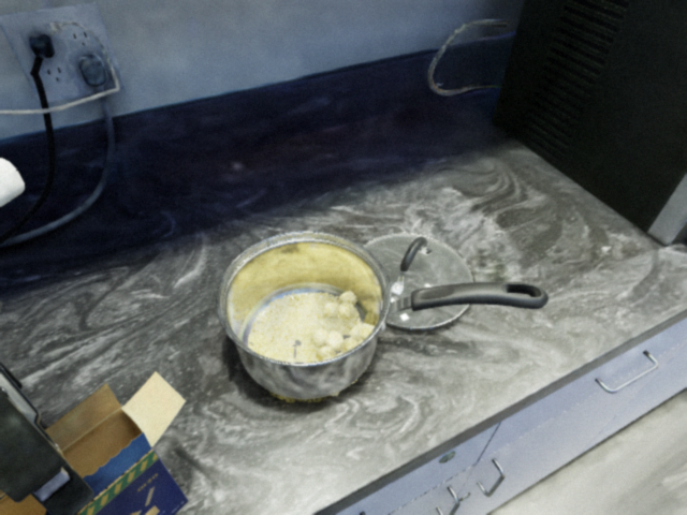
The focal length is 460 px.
Operator: Distance between the white cable at (29, 112) and the cupboard door at (535, 459) please
In centimeters, please. Answer in JSON.
Robot: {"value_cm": 101.0}
Operator: Is pixel (540, 471) less than 50 cm from the camera? Answer in JSON.
Robot: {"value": false}
Operator: Could you estimate how far the steel pot at (294, 273) is from the camera, in centimeters? Answer in JSON.
Robot: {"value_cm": 56.6}
Operator: Please verify whether the lens is less than 30 cm from pixel (120, 105). Answer in JSON.
Robot: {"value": false}
